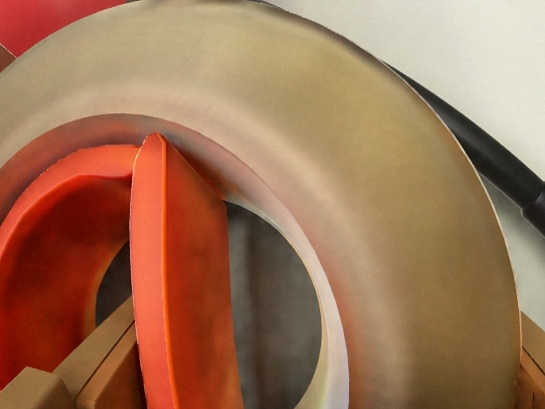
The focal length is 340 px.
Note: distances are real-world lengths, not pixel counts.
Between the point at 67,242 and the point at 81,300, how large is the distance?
2.4cm

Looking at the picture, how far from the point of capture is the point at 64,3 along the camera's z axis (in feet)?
0.54

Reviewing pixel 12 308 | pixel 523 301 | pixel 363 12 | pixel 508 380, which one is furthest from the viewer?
pixel 363 12

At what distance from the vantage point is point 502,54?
0.383 feet

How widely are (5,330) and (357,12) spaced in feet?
0.53

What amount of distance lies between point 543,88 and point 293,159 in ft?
0.48

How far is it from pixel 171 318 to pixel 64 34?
57mm

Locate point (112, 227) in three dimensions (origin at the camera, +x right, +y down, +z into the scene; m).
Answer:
(-0.042, 0.005, 0.081)

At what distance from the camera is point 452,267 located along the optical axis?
0.04 metres

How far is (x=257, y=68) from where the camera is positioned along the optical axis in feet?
0.15

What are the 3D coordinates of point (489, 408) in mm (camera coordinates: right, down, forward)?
(28, 27, 32)

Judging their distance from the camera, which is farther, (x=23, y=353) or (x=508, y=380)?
(x=23, y=353)

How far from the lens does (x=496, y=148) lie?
0.09 metres

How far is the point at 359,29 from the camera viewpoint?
0.12m

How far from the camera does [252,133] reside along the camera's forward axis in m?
0.04

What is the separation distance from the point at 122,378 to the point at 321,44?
0.06 m

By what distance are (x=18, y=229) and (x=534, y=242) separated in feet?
0.50

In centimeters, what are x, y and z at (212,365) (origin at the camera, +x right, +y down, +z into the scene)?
(-1.3, 3.2, 6.1)

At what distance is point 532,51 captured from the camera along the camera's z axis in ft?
0.38

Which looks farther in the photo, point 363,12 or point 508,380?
point 363,12

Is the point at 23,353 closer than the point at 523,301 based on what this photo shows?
Yes

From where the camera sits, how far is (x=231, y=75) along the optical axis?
0.149ft

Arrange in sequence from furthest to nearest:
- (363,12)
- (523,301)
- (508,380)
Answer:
(363,12) → (523,301) → (508,380)
